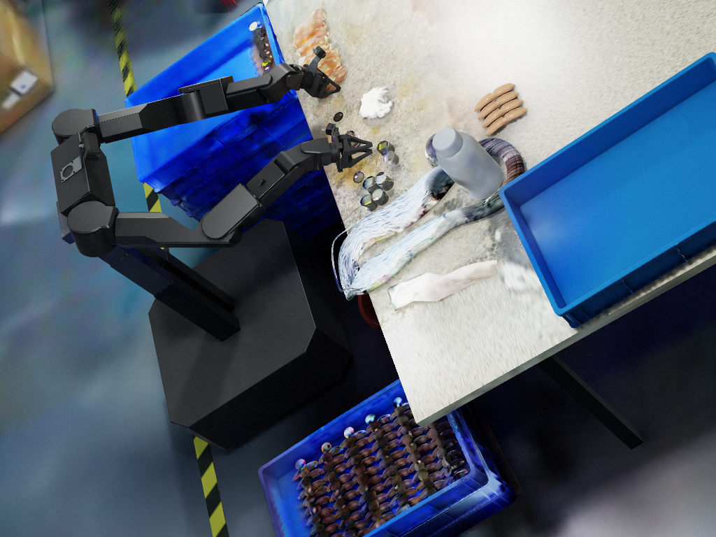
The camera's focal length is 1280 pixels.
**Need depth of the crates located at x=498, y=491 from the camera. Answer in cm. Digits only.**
360

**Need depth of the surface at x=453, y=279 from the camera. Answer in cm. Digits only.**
322

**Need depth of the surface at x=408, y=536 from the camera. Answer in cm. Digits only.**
365

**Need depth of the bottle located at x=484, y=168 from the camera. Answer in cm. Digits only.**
323

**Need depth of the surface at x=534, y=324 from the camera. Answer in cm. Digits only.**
304

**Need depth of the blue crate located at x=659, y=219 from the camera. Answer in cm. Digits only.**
297

